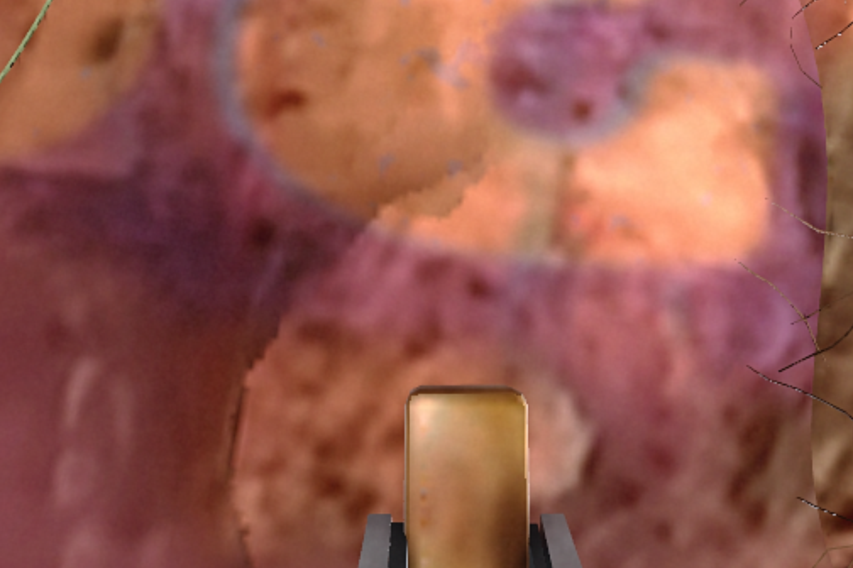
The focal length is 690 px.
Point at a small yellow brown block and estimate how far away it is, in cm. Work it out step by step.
Location: (467, 523)
Edge pixels: (404, 491), (529, 491)
Apparent span = 529 − 404 = 125 px
Actual span ≈ 2.1 cm
Depth = focal length × actual span / apparent span = 690 × 2.1 / 125 = 11.6 cm
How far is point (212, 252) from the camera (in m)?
0.171
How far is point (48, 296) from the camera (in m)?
0.170
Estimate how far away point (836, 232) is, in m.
0.171
